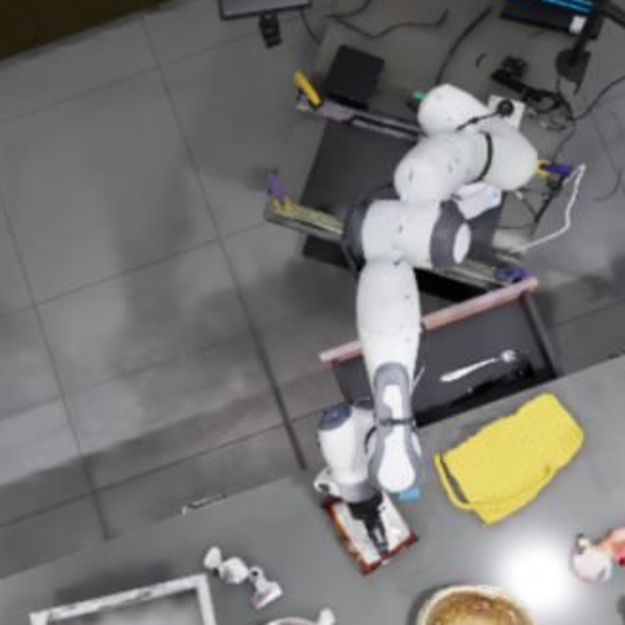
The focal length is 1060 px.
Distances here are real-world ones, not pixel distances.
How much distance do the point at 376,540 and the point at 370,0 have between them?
49.95 inches

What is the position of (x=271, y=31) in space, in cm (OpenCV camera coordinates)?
(-7.9, -54.1, 204.8)

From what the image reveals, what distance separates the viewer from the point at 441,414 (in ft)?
7.784

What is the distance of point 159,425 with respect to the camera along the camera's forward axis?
3179 millimetres

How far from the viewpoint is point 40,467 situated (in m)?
3.167

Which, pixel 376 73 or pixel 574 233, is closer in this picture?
pixel 376 73

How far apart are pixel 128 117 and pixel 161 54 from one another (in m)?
0.233

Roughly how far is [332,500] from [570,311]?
129.8 centimetres

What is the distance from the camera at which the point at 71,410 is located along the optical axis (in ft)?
10.490

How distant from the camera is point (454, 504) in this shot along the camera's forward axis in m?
2.195

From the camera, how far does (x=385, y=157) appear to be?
2421 mm

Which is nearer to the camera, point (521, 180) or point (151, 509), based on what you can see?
point (521, 180)

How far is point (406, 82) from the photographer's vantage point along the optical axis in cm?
247.5

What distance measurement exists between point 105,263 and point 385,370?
66.22 inches

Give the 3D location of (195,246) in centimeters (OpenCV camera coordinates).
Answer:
(-36.3, -20.4, 328.3)

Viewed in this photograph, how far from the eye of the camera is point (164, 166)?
333.7 cm

